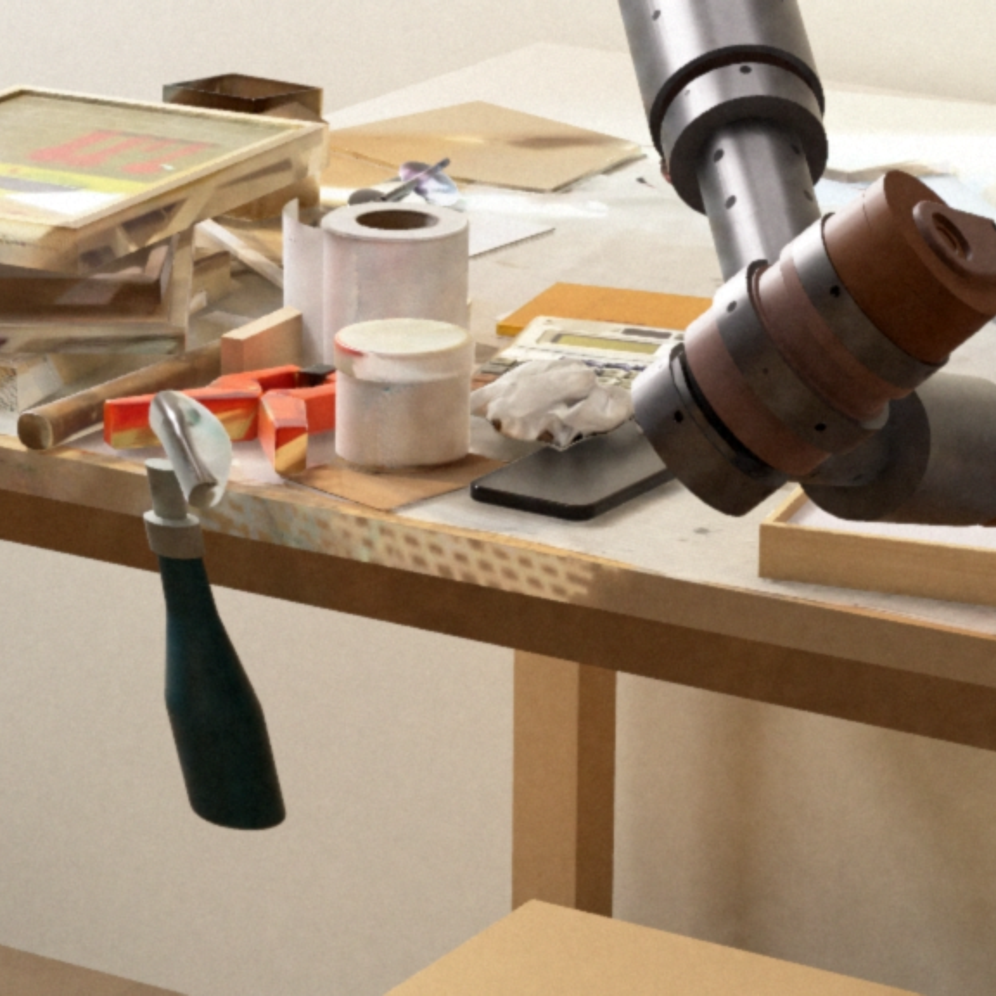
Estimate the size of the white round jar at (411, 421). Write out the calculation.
True size ≈ 7.2 cm
Opposite edges: (335, 421), (469, 421)
Size in pixels = 469 - 335 = 134 px
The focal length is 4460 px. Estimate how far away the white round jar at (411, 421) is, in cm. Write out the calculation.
Distance = focal length × true size / size in pixels = 4460 × 7.2 / 134 = 239.6 cm
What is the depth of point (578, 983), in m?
3.362
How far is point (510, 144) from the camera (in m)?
3.079
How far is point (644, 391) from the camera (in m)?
1.560
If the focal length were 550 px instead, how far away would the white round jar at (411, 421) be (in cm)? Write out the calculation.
Distance = focal length × true size / size in pixels = 550 × 7.2 / 134 = 29.6 cm
